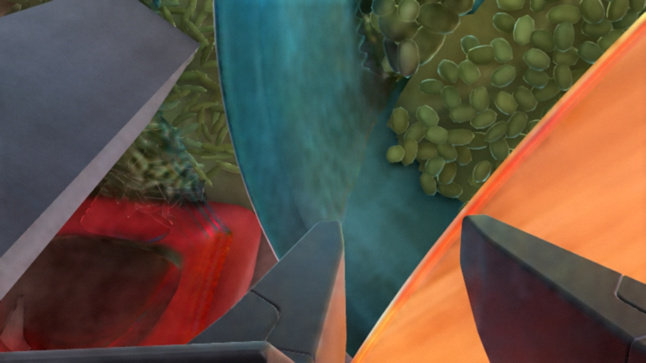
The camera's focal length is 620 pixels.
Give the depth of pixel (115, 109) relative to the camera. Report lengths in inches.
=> 21.2
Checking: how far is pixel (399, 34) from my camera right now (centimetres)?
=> 27.6
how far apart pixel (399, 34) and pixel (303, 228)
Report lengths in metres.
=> 0.103
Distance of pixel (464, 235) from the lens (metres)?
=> 0.110
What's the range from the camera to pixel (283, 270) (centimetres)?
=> 8.5
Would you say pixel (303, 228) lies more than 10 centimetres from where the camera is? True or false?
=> True.
